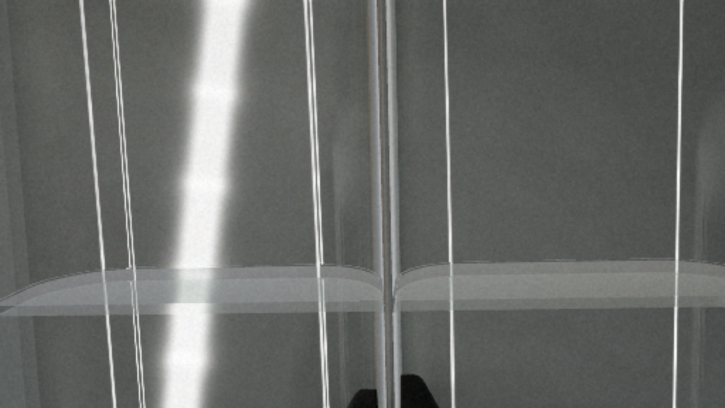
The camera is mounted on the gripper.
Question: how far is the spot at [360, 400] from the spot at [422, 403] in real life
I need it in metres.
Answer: Approx. 0.012 m

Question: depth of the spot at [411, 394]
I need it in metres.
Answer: Approx. 0.096 m

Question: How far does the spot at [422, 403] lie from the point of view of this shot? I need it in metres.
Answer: Approx. 0.093 m

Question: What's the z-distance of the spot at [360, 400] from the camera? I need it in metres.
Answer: Approx. 0.102 m

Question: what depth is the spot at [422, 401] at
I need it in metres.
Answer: Approx. 0.094 m

